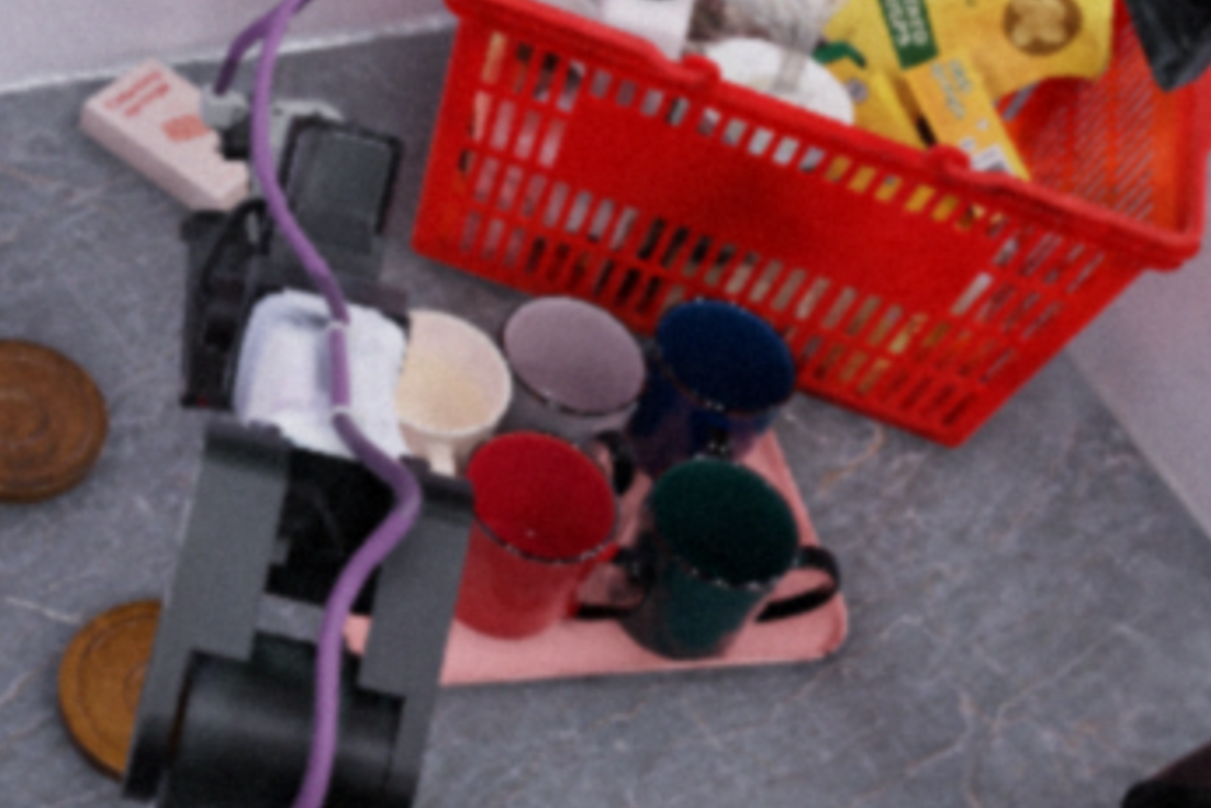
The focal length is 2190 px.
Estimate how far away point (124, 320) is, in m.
1.319
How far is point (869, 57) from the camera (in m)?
1.431
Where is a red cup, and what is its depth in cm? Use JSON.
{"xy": [530, 575], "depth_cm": 116.8}
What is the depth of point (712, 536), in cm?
127.2
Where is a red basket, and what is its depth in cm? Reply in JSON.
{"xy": [922, 264], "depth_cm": 127.9}
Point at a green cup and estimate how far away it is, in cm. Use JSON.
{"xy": [743, 519], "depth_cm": 125.0}
